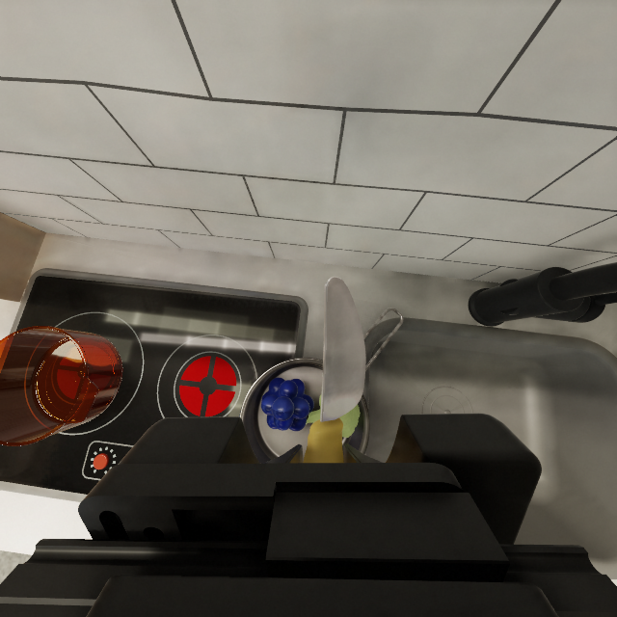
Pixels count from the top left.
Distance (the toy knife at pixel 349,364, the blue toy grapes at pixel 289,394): 8 centimeters
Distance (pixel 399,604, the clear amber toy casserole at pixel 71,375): 29 centimeters
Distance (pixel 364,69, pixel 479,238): 13 centimeters
